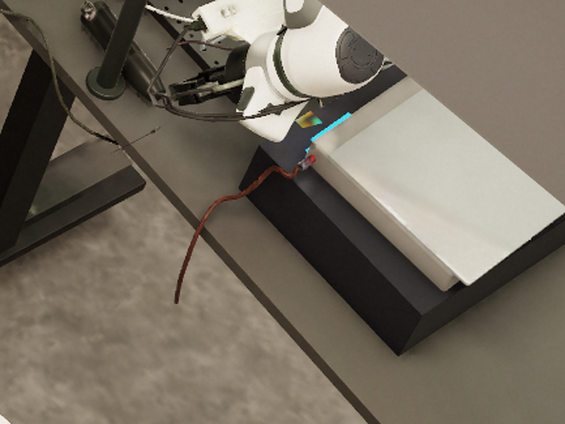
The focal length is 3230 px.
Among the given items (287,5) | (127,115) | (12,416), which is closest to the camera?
(287,5)

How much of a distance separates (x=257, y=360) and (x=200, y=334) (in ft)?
0.33

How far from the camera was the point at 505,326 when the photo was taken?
4050 millimetres

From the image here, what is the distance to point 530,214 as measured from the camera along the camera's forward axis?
156.79 inches

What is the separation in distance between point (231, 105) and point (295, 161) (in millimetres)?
184

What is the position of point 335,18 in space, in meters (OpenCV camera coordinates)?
(0.062, -0.223, 3.732)

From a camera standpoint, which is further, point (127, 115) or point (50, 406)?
point (50, 406)

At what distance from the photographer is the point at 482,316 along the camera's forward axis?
404.9 centimetres

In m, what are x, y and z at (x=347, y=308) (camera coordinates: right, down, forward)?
(0.081, 0.119, 3.993)

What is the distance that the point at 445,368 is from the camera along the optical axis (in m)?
3.98

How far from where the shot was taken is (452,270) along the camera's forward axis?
3.89 meters

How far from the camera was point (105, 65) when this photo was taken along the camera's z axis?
13.273 ft

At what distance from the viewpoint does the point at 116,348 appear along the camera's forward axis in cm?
506.4

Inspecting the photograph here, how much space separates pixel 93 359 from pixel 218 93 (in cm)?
120.9

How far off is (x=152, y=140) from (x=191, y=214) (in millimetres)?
116

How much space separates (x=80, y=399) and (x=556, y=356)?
1151mm

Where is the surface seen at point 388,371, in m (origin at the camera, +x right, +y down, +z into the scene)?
(0.129, 0.195, 3.954)

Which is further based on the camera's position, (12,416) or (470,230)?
(12,416)

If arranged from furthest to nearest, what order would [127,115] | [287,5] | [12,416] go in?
[12,416], [127,115], [287,5]

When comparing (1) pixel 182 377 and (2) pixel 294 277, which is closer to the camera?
(2) pixel 294 277

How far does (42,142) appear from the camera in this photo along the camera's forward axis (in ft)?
15.61

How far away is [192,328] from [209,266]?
0.424 ft

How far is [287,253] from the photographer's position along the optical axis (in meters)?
4.02
